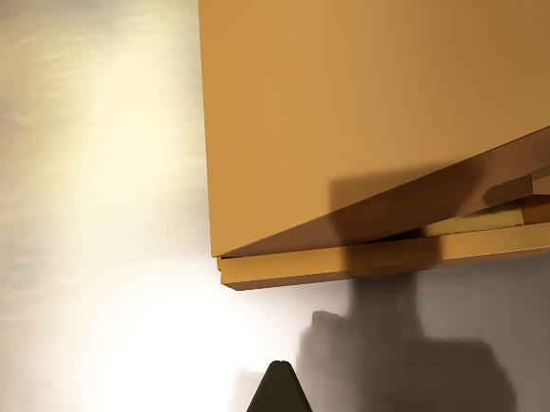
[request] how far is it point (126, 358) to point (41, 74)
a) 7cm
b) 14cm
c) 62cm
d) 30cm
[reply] b
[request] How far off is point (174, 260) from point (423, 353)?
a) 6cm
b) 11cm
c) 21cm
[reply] b
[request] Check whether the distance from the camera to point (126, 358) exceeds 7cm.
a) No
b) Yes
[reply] b
